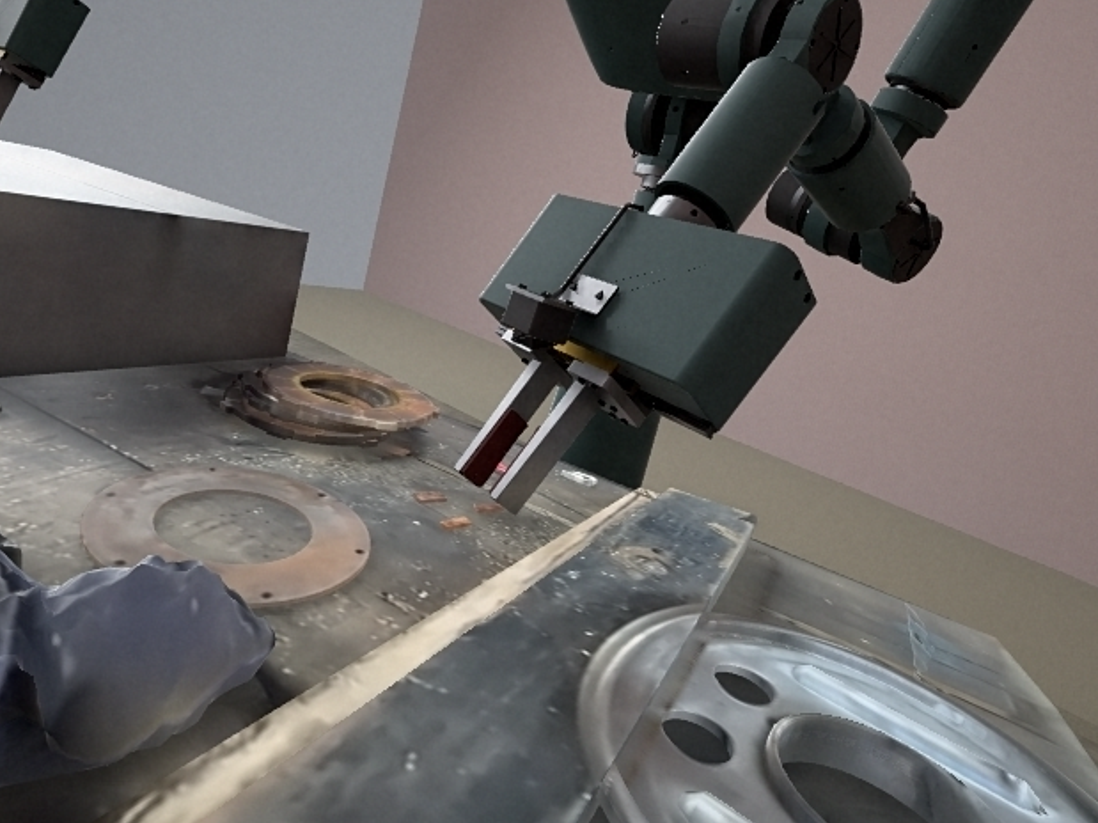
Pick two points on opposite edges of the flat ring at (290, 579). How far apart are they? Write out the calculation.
Actual span ≈ 10.5 cm
Opposite edges: (96, 494), (363, 567)
Apparent span = √((363 - 96)² + (567 - 494)²) = 277 px
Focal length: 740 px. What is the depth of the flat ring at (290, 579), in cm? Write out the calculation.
Distance = focal length × actual span / apparent span = 740 × 10.5 / 277 = 28.1 cm
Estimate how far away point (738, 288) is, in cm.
30.3
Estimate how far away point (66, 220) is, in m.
0.376
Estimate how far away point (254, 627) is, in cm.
20.6
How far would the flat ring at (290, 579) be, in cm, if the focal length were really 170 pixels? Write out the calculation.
Distance = focal length × actual span / apparent span = 170 × 10.5 / 277 = 6.4 cm
